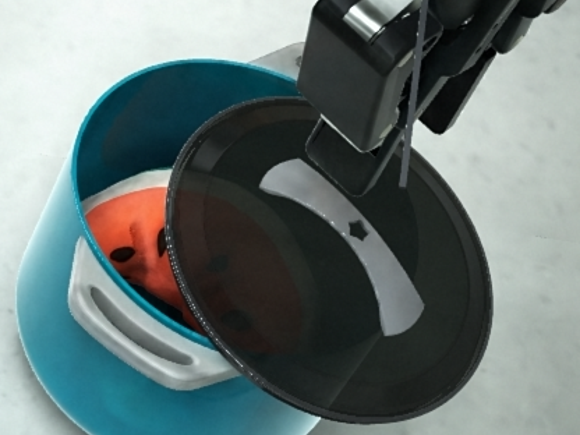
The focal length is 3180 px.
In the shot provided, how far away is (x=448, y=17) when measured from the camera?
2.770 feet

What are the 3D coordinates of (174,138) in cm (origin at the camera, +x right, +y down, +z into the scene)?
(-3.7, -2.6, 103.3)

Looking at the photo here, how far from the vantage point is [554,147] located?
1151 millimetres

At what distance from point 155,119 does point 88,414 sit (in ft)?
0.331

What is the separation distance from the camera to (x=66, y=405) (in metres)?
0.990

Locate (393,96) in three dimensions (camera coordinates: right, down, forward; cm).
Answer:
(2.7, -3.2, 83.8)

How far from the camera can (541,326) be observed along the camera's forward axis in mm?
1098

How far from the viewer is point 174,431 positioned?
0.976 meters

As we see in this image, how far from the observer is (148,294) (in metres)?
1.043

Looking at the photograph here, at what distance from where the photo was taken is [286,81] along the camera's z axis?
1.012 m

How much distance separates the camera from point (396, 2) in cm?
81.7

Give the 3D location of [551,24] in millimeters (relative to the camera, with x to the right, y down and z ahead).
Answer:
(98, -72, 1188)

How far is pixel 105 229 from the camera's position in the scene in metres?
1.007
